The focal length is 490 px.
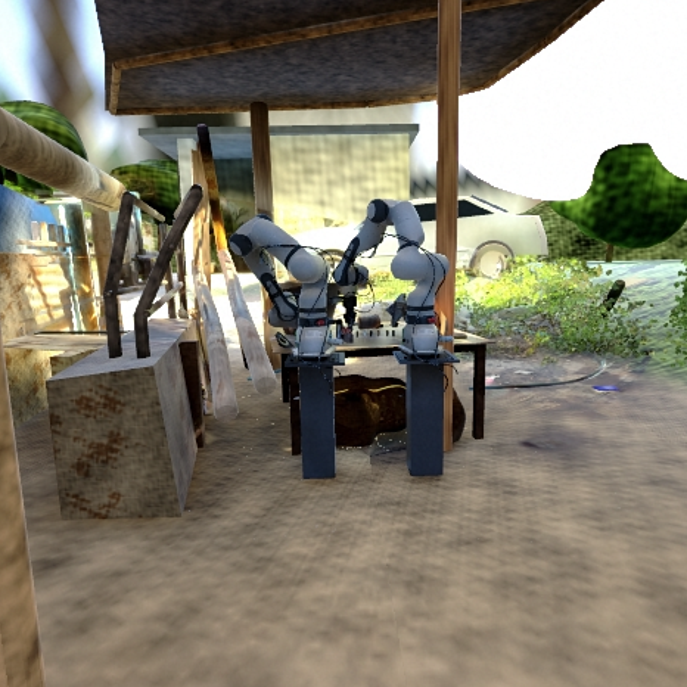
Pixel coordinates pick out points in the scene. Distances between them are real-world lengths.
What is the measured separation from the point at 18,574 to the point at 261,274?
1564mm

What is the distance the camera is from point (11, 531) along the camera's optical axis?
75.4cm

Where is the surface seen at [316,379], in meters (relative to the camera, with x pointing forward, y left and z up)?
(1.925, 0.107, -0.143)

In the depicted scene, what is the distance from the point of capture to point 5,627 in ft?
2.478

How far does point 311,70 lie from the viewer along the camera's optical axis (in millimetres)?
3328

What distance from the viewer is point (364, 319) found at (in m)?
2.815

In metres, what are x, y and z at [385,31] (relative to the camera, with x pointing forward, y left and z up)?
(2.804, -0.243, 1.795)

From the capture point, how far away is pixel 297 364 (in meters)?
1.861

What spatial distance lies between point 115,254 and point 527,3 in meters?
2.407

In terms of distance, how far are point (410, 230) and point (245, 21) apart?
66.43 inches

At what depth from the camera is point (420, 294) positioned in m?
1.938

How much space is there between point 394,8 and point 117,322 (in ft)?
6.987

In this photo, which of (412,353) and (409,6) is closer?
(412,353)

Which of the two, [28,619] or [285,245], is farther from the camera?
[285,245]

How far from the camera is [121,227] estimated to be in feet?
6.384

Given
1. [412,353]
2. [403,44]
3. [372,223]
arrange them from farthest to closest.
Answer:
[403,44] > [372,223] > [412,353]

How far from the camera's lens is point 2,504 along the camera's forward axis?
2.425ft

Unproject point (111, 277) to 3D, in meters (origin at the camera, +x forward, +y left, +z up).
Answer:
(1.893, 0.898, 0.253)

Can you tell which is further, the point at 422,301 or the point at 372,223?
the point at 372,223

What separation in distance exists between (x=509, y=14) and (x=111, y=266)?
8.008 feet

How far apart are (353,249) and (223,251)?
1349 mm

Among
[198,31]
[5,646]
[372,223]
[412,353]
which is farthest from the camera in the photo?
[198,31]

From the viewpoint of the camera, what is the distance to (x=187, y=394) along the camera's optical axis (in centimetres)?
232.9
